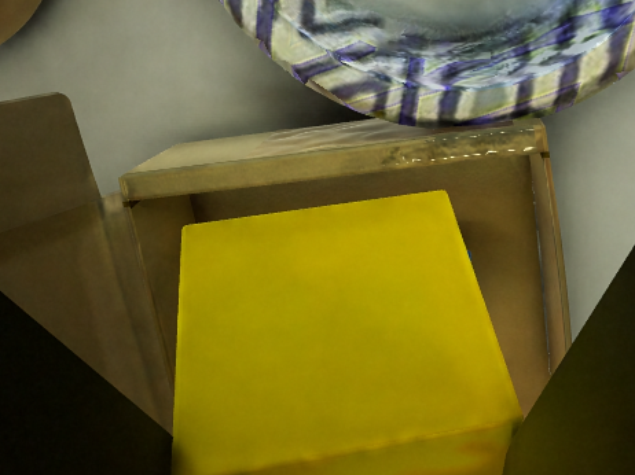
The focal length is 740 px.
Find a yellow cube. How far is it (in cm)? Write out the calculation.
Position in the image: (294, 319)
Opposite edges: (173, 426), (502, 356)
Apparent span = sqrt((502 - 173)^2 + (426 - 356)^2) = 336 px
Actual span: about 2.9 cm
Depth = focal length * actual span / apparent span = 740 * 2.9 / 336 = 6.4 cm
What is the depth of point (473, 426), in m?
0.061
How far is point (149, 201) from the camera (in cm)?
22.3
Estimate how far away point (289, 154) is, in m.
0.205
